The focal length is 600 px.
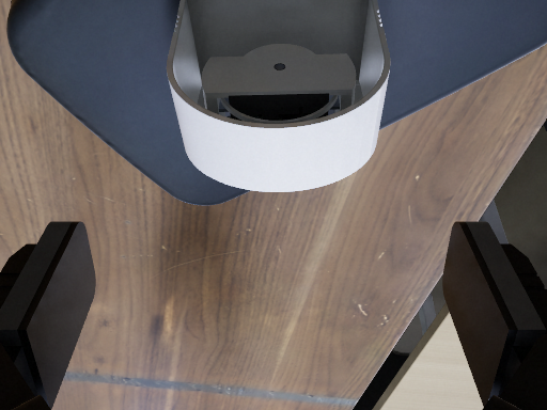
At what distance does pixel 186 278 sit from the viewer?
1.714ft

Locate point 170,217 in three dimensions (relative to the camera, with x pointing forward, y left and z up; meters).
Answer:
(0.464, 0.080, -0.010)

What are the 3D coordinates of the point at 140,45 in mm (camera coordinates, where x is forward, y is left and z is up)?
(266, 59, 71)

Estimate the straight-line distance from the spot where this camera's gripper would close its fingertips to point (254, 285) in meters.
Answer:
0.388

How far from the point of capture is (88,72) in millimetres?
277

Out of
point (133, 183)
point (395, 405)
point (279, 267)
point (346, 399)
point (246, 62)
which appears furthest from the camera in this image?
point (395, 405)

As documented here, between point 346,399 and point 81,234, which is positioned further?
point 346,399

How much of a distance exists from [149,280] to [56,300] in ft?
1.354

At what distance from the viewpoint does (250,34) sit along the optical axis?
0.258 meters

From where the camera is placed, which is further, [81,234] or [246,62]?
[246,62]

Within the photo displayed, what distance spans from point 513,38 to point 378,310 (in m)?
0.341

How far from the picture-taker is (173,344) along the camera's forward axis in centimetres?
60.6

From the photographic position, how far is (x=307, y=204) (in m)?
0.452

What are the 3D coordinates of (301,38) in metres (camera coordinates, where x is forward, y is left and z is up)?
(0.260, -0.012, 0.072)

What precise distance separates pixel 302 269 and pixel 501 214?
140.2 cm

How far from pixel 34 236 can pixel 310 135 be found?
0.358 metres

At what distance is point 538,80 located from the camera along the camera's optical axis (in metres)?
0.369

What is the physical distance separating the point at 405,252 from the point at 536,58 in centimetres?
19.3

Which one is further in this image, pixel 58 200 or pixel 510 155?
pixel 58 200

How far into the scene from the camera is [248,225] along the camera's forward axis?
47.1cm

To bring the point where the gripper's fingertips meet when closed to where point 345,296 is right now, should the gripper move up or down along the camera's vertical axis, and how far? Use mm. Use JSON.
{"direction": "down", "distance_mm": 75}

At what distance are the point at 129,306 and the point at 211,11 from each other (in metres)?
0.369

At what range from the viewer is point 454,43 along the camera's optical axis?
26.4cm

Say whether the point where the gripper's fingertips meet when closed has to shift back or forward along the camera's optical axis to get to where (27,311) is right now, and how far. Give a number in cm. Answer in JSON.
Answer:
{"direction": "back", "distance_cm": 3.8}

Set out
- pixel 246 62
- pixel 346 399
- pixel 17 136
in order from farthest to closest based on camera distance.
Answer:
pixel 346 399 > pixel 17 136 > pixel 246 62

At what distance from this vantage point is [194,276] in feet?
1.706

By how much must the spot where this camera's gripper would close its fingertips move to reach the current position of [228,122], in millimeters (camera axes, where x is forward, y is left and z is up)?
(42, 13, 34)
